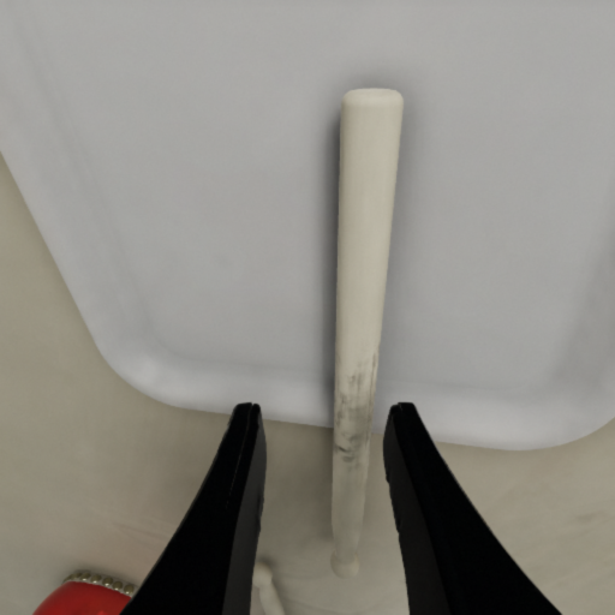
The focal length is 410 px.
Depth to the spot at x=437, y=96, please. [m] Around 0.100 metres.
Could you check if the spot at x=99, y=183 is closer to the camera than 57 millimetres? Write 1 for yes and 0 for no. 0
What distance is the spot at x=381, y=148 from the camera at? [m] Around 0.094 metres.
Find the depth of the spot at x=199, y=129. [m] Around 0.118 metres.
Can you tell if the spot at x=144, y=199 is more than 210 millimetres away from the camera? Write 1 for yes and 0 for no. 0
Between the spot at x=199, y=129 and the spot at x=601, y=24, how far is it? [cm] Around 9.9 centimetres.
